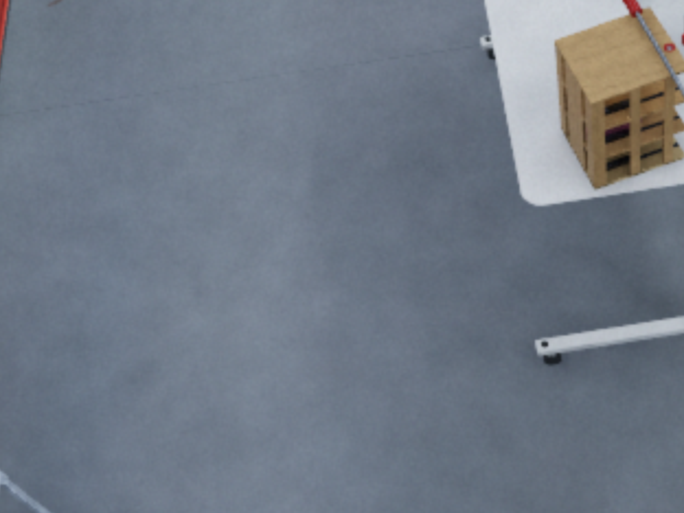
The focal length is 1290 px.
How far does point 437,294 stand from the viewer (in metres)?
3.279

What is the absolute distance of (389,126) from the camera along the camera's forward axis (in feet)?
11.797

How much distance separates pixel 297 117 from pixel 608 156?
1.481m

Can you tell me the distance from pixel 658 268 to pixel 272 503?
1094 millimetres

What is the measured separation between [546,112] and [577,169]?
15.1cm

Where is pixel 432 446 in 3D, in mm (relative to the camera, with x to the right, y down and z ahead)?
(211, 438, 3066)

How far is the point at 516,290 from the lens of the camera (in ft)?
10.644

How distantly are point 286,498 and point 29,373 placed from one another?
31.18 inches

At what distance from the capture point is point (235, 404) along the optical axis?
321.8 centimetres

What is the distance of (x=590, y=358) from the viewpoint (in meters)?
3.110

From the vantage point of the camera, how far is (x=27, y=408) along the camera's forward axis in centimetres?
332.0

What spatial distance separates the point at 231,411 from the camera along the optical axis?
3211 mm

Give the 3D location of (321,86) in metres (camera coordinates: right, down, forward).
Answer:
(-0.060, -0.494, 3.719)

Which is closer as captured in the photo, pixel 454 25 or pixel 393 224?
pixel 393 224

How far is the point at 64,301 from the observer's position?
3478mm

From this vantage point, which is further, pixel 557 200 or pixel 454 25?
pixel 454 25

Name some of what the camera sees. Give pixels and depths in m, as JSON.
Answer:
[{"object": "wooden slatted structure", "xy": [617, 84], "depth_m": 2.213}]

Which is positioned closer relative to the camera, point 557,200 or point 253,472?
point 557,200
